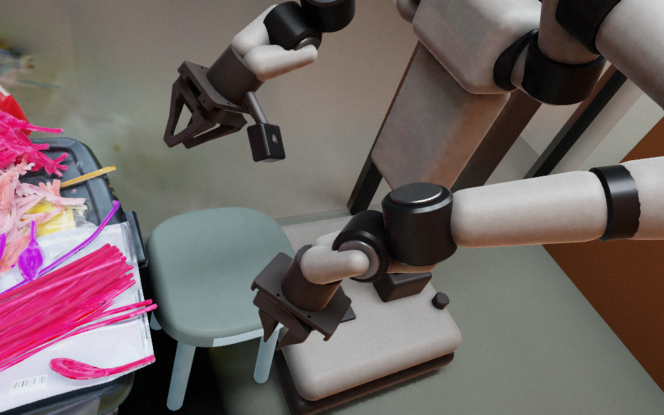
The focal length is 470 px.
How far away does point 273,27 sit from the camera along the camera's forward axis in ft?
1.75

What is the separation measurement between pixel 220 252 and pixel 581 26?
717 mm

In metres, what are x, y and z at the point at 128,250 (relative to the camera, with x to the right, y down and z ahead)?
(-0.327, 0.069, 0.756)

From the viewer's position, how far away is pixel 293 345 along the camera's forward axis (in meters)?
1.08

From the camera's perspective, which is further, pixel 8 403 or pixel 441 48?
pixel 441 48

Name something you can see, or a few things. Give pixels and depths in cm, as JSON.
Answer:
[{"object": "pink pipe cleaner petal", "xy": [69, 368], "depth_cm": 58.6}, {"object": "loose purple petal", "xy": [34, 262], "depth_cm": 69.8}, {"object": "pink pipe cleaners", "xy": [43, 290], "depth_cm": 63.7}, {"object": "thin purple rod", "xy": [115, 204], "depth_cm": 79.5}]

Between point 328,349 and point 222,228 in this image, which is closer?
point 222,228

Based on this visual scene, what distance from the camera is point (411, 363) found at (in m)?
1.16

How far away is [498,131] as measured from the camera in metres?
0.87

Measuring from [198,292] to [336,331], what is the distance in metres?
0.39

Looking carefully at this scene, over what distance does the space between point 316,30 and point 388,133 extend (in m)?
0.40

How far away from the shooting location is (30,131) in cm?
86.8

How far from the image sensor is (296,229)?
51.42 inches

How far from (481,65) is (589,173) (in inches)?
12.33

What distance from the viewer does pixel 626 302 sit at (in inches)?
62.92

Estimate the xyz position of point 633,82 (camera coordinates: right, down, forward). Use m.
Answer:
(0.312, -0.130, 0.485)

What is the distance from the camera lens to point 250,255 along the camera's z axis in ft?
3.14

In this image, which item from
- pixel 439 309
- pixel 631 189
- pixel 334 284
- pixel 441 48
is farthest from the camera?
pixel 439 309
